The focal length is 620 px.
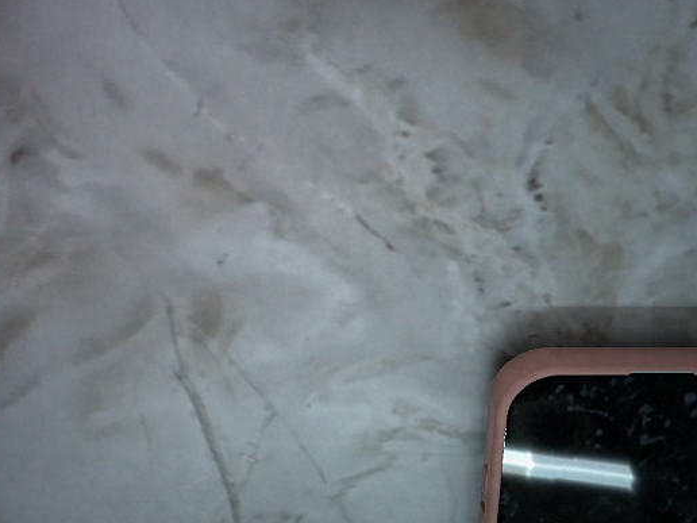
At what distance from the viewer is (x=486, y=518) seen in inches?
6.34

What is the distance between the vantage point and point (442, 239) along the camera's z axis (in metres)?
0.148

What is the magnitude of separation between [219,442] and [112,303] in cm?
4.7

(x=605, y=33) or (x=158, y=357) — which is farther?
(x=158, y=357)

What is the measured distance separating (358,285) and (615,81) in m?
0.074

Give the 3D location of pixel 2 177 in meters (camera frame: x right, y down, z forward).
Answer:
(-0.082, -0.020, 0.143)

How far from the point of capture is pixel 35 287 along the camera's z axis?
0.152 m

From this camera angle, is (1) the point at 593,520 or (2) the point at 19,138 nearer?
(2) the point at 19,138

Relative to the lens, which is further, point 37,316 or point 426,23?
point 37,316

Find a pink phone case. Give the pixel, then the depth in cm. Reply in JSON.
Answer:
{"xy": [659, 361], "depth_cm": 14.6}

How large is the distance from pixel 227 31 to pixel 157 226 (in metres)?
0.048

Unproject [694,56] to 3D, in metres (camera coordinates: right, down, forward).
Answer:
(0.075, -0.045, 0.135)

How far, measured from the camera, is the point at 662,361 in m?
0.146

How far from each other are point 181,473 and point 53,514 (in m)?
0.040

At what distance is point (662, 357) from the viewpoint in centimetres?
14.8

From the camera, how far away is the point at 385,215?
14.6 cm

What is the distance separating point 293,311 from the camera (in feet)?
0.506

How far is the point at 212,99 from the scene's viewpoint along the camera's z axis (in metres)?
0.137
